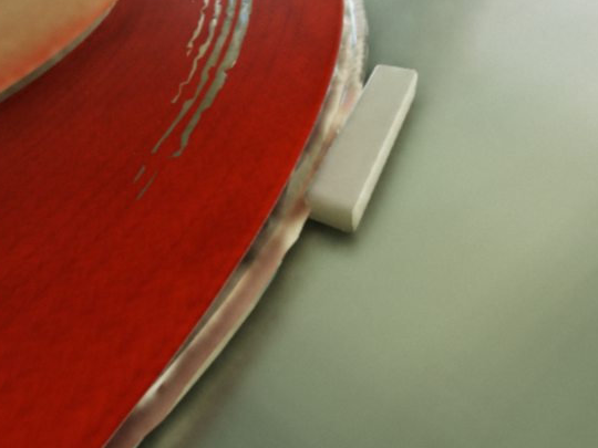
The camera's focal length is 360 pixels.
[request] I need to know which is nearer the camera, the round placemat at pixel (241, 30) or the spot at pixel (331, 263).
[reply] the spot at pixel (331, 263)
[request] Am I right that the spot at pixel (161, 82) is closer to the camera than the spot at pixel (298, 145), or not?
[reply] no
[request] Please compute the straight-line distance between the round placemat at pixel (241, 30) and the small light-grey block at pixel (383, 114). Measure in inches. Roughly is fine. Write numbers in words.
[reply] two inches
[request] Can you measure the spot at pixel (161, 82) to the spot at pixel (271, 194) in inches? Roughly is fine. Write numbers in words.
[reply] two inches
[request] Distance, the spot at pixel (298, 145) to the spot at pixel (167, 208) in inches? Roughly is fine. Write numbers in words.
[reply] one inch
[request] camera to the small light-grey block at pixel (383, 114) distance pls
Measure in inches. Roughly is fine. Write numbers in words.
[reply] three inches
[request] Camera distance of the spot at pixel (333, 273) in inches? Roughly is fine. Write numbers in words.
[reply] three inches
